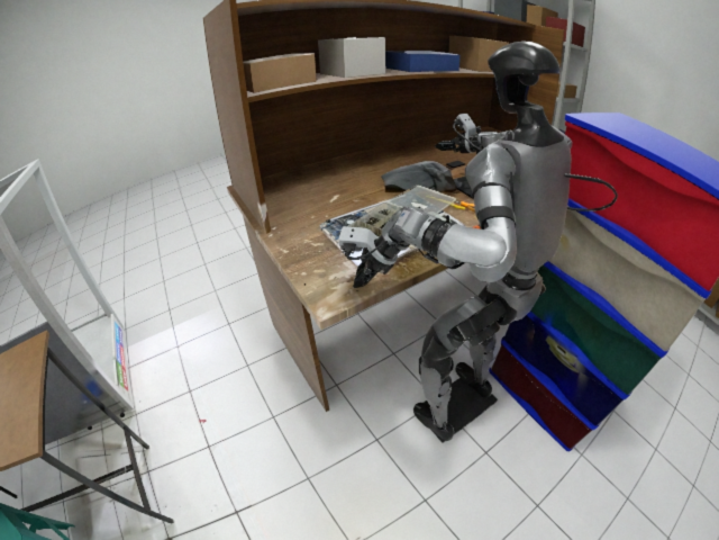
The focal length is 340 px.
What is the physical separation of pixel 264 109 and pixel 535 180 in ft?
3.086

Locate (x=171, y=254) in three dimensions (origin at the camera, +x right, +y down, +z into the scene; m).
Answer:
(-1.355, -0.109, 2.201)

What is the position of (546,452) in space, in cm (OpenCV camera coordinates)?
(75.0, 73.2, 108.9)

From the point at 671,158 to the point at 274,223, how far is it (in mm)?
1071

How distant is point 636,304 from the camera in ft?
2.305

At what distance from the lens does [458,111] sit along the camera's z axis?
1584mm

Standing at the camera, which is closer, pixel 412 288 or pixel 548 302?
pixel 548 302

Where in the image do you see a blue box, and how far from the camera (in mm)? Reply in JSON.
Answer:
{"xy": [425, 57], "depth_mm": 1064}

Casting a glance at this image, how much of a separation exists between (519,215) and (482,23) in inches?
54.33

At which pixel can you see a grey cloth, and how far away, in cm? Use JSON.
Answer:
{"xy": [431, 174], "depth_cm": 110.6}

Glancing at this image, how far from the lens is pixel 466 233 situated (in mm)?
492

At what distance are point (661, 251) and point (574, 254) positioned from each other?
10.92 inches

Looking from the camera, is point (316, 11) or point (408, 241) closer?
point (408, 241)

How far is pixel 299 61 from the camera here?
0.859 metres

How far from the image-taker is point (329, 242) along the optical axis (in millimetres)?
886

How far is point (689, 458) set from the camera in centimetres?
87.5

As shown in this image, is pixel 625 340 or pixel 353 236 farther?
pixel 625 340

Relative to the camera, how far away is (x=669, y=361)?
1.307 m

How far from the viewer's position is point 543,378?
3.661ft
